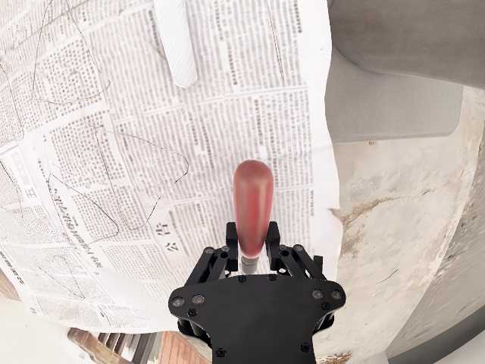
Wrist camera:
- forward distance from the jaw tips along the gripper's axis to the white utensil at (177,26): 11 mm
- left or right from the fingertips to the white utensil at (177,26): Left
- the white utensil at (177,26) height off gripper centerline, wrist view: 138 mm up
